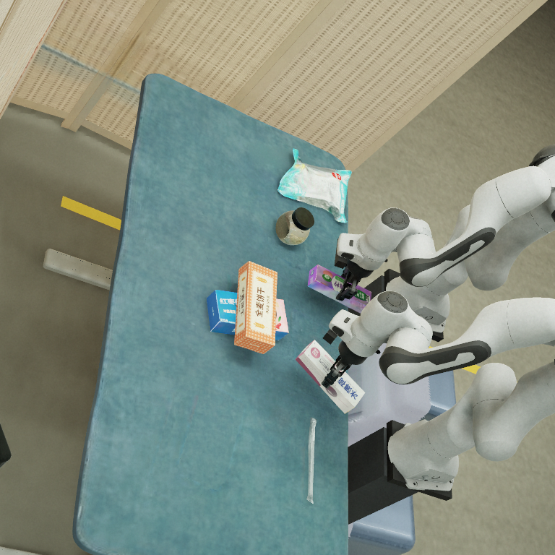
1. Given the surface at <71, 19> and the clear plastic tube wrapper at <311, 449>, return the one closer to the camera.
The clear plastic tube wrapper at <311, 449>.
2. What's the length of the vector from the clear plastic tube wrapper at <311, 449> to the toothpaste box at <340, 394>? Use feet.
Roughly 0.5 feet.
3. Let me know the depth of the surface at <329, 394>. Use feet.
Roughly 8.3 feet.
